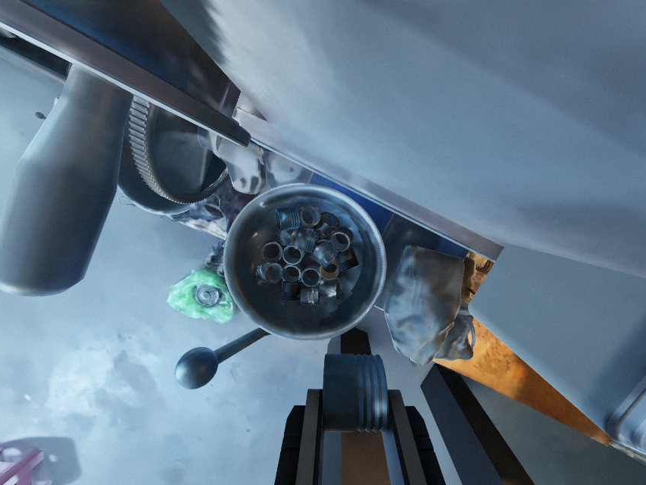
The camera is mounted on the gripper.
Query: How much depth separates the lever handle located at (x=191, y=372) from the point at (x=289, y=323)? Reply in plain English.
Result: The distance from the camera to the point at (x=289, y=323) minus the distance to the lever handle located at (x=191, y=372) comes out to 2.5 inches.
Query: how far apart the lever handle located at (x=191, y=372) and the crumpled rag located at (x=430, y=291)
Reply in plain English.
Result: The lever handle located at (x=191, y=372) and the crumpled rag located at (x=430, y=291) are 10.9 inches apart.
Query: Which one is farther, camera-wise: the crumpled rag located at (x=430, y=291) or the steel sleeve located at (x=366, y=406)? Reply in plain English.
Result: Checking the crumpled rag located at (x=430, y=291) against the steel sleeve located at (x=366, y=406), the farther from the camera turns out to be the crumpled rag.
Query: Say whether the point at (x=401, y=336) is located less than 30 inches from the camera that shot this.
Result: yes
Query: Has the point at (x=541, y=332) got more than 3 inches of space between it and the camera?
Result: yes
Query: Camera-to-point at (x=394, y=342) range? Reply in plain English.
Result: The depth of the point at (x=394, y=342) is 12.1 inches.
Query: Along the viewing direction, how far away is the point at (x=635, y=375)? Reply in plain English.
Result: In this image, the depth of the point at (x=635, y=375) is roughly 3.9 inches.
